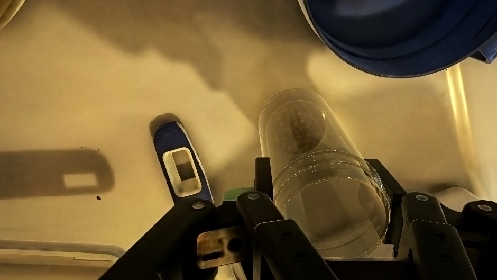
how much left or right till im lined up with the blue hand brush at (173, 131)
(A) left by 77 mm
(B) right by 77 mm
(A)
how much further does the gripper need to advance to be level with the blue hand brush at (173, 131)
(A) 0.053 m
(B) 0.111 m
(A)
